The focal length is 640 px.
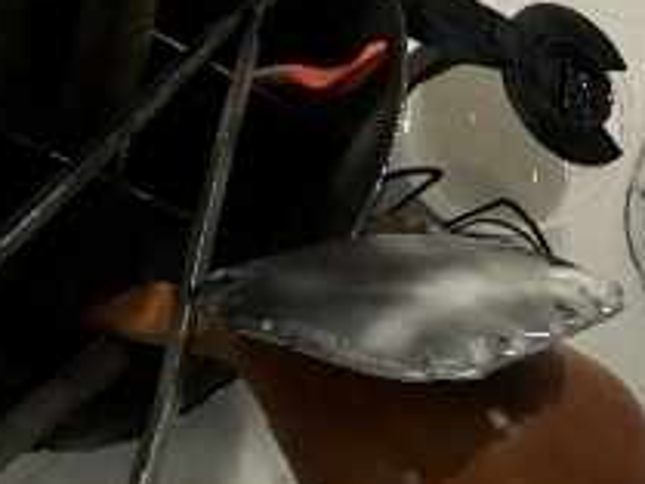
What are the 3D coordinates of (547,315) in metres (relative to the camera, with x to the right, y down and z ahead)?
(0.037, 0.012, 0.102)

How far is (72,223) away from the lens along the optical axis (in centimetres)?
26.0

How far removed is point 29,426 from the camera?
16.0 centimetres

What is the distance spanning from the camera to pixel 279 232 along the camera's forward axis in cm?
29.8

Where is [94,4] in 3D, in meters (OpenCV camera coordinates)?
(-0.072, -0.076, 0.211)

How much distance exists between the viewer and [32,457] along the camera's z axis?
283mm

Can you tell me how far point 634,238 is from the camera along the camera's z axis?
44.2cm

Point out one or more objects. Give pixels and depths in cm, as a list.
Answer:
- metal utensil (415, 297): 10.6 cm

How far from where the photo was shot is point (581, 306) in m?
0.105

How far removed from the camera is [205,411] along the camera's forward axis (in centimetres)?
31.1

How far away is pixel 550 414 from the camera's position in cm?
11.8
